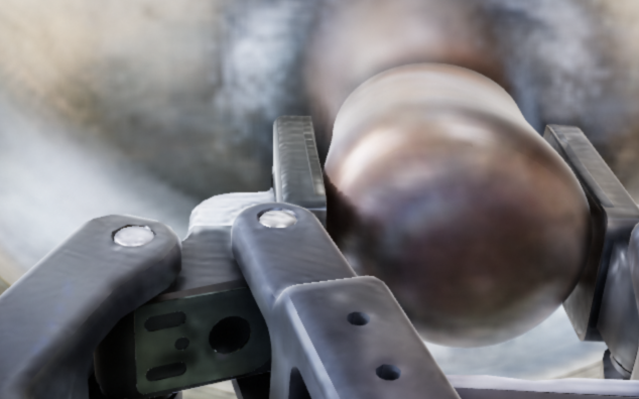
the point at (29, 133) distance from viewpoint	17 cm
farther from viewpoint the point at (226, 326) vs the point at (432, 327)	the point at (432, 327)
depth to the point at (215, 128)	16 cm
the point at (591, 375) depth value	26 cm
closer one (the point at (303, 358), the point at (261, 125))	the point at (303, 358)
